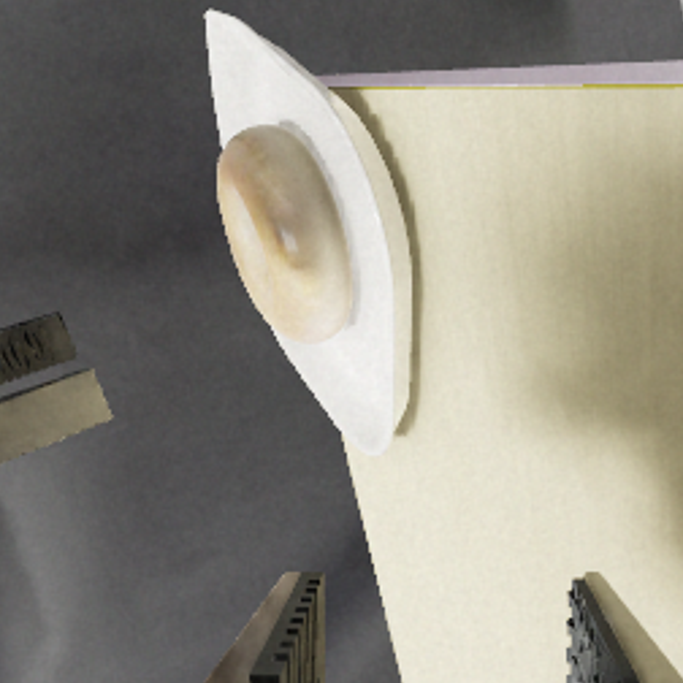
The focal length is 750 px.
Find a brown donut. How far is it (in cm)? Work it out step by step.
Pixel: (272, 193)
Edge pixels: (250, 127), (321, 341)
Size in the image = sqrt((321 - 250)^2 + (341 - 127)^2) = 225 px
True size ≈ 7.7 cm
Distance from the camera = focal length * true size / size in the image = 750 * 7.7 / 225 = 25.7 cm
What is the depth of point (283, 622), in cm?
11.4
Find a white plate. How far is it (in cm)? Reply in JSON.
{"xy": [326, 126], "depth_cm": 24.4}
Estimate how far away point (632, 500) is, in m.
0.177
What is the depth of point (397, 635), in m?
0.420
